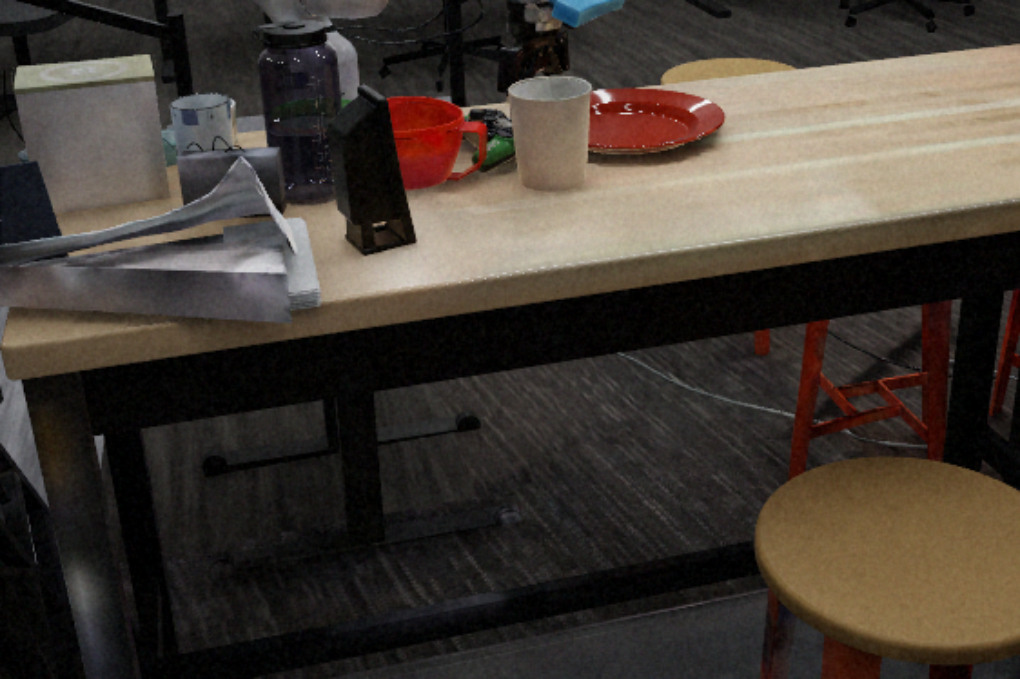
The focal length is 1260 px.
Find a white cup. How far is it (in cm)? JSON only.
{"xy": [549, 122], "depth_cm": 144.9}
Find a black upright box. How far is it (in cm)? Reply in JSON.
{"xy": [363, 147], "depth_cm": 130.2}
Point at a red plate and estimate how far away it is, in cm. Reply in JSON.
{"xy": [639, 135], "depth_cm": 166.0}
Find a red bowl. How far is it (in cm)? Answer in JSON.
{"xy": [418, 146], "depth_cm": 147.8}
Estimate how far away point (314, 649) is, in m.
1.764
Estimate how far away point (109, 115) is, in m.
1.470
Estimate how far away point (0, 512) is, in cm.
188.5
